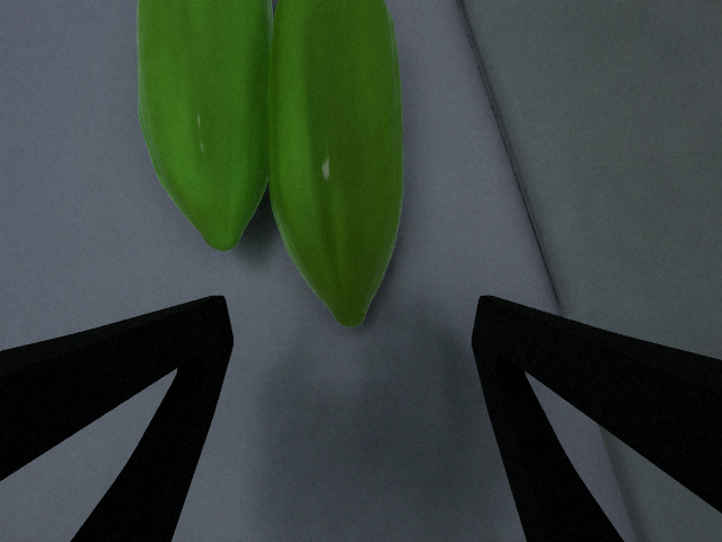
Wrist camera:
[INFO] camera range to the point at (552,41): 12.2 cm
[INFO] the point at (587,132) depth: 11.9 cm
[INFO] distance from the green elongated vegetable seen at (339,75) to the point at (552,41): 7.9 cm
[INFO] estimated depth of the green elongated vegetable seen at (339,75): 10.9 cm
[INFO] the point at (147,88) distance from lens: 11.1 cm
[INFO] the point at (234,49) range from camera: 11.7 cm
